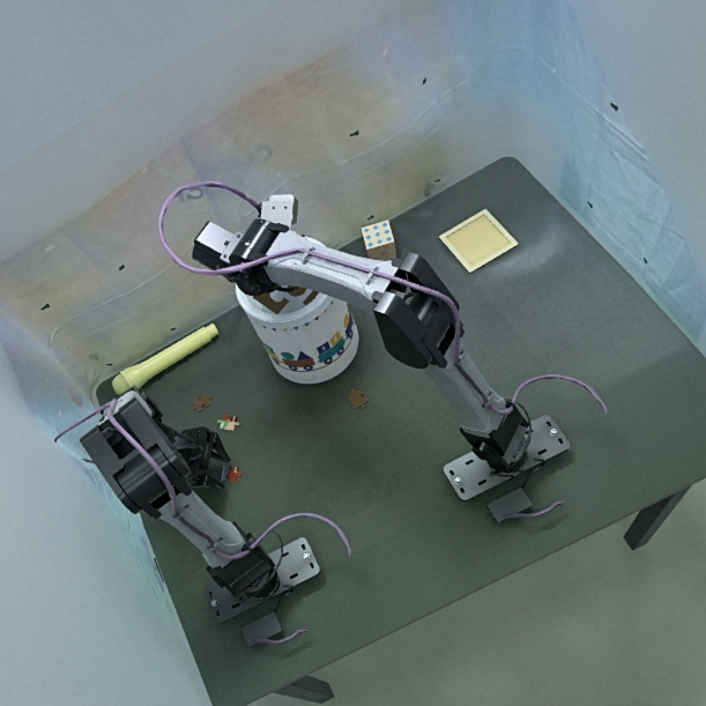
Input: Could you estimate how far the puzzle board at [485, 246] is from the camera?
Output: About 4.8 feet from the camera.
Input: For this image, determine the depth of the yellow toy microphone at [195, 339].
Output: About 4.7 feet.
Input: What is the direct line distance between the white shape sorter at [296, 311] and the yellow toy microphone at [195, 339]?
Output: Just about 1.1 feet.
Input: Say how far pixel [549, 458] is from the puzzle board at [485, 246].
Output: Around 1.5 feet.
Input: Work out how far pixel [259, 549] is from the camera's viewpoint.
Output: Roughly 3.5 feet.
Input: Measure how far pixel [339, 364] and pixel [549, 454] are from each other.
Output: Roughly 1.3 feet in a straight line.
